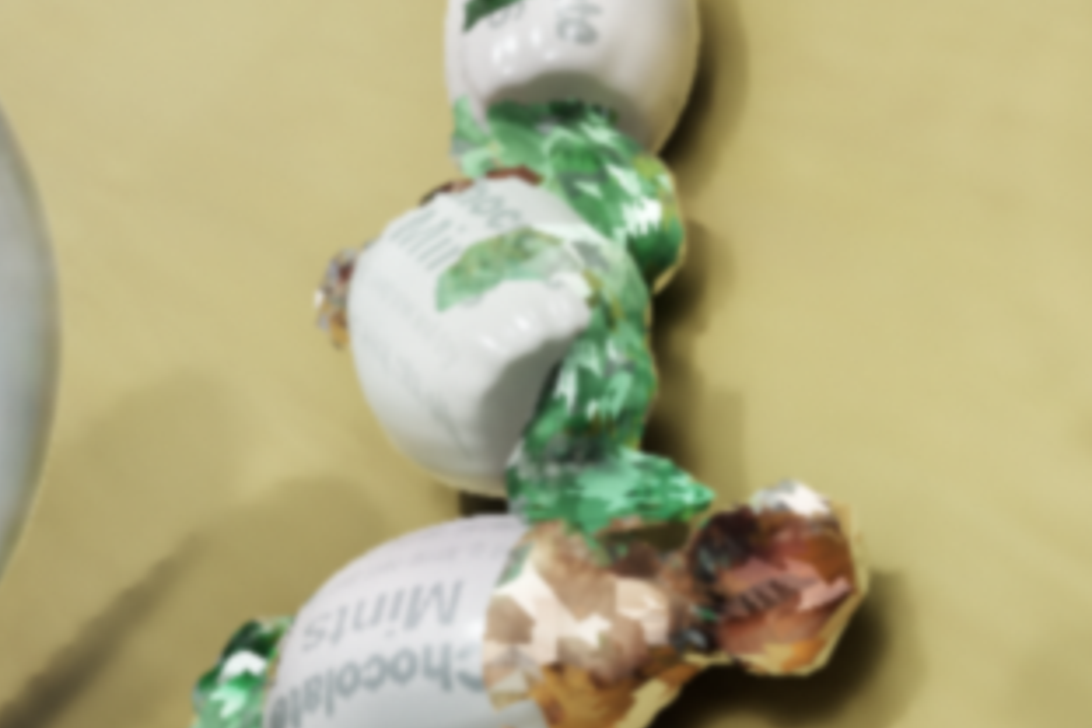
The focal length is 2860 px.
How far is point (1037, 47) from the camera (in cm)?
20.4
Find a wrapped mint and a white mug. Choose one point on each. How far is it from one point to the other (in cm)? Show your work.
Wrapped mint: at (593, 50), depth ~ 21.2 cm
White mug: at (15, 309), depth ~ 20.1 cm
Difference across the image ~ 4.4 cm
Depth difference = 21.2 - 20.1 = 1.1 cm
Straight-line distance = sqrt(difference across the image**2 + depth difference**2) = sqrt(4.4**2 + 1.1**2) = 4.5 cm
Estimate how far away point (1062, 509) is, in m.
0.174
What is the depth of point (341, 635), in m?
0.180
